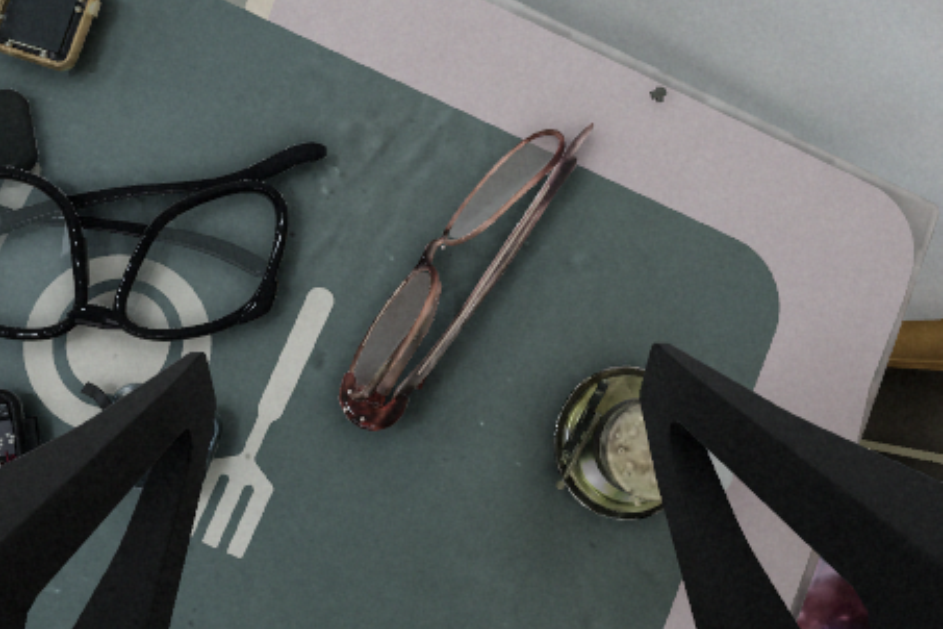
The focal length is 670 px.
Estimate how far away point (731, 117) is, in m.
0.305
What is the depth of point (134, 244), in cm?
27.4
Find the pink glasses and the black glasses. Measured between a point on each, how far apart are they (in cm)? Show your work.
Pink glasses: pixel (384, 357), depth ≈ 25.8 cm
Black glasses: pixel (171, 282), depth ≈ 26.7 cm
Offset across the image ≈ 9.0 cm
Depth offset = 26.7 - 25.8 = 0.9 cm
Total distance = √(offset across the image² + depth offset²) = √(9.0² + 0.9²) = 9.0 cm
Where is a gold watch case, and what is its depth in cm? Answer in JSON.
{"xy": [34, 30], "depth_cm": 27.0}
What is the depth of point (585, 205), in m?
0.295
